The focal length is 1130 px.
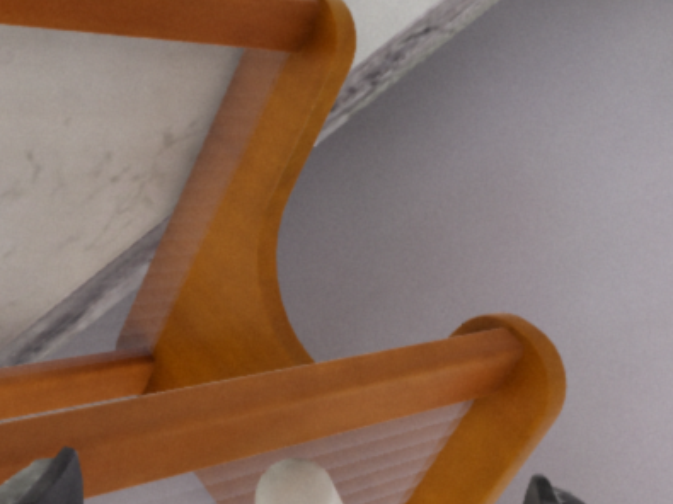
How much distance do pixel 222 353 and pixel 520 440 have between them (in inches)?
5.41

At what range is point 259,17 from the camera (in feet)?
1.239

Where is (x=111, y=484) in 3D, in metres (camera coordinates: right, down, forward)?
(-0.049, 0.051, 0.244)

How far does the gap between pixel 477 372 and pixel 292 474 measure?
0.227ft

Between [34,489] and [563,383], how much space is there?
24.1 centimetres

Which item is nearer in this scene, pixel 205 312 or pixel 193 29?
pixel 193 29

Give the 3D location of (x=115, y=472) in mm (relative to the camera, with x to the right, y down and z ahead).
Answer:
(-48, 48, 242)

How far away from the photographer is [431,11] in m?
0.528

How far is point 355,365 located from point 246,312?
0.140 m

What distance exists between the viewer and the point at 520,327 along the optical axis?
0.349 metres

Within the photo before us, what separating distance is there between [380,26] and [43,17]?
0.590 ft

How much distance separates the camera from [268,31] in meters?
0.385

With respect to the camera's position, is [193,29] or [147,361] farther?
[147,361]

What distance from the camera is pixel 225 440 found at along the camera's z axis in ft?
0.865

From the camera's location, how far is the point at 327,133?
1.766ft

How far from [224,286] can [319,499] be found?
16.0 centimetres

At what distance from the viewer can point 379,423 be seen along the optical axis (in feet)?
1.027

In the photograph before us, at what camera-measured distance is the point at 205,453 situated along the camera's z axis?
10.30 inches

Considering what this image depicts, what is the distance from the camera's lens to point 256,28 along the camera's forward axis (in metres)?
0.380

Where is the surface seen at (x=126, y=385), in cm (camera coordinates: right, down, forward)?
(-8.7, 5.6, 46.7)
